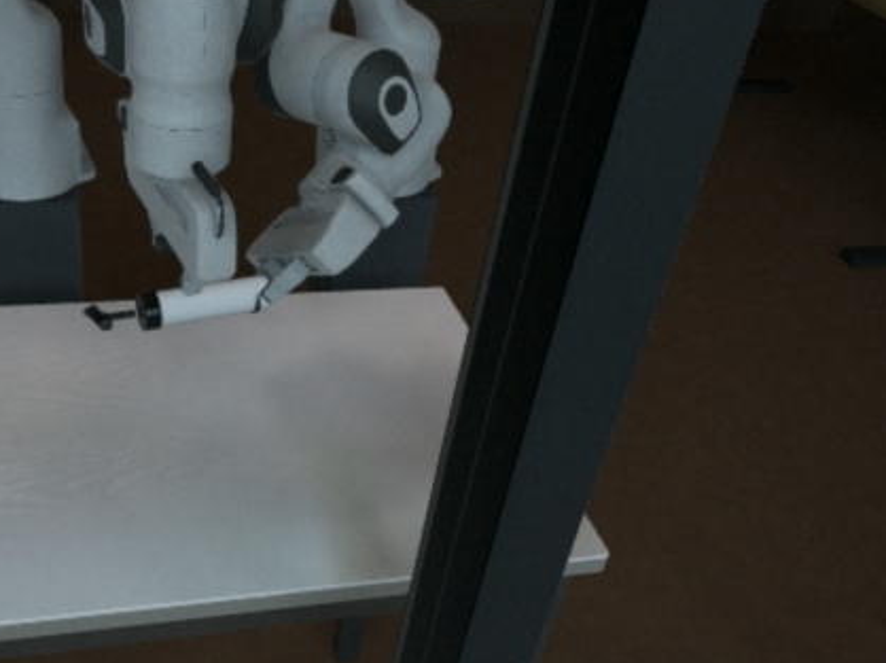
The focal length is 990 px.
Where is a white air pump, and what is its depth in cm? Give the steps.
Position in the image: (168, 301)
Endpoints: (91, 319), (260, 295)
Size in pixels = √((260 - 91)² + (319 - 295)²) = 171 px
True size ≈ 16.8 cm
Distance from the camera = focal length · true size / size in pixels = 990 · 16.8 / 171 = 97.3 cm
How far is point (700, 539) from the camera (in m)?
2.032
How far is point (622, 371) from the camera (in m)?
0.519
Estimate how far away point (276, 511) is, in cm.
98.0
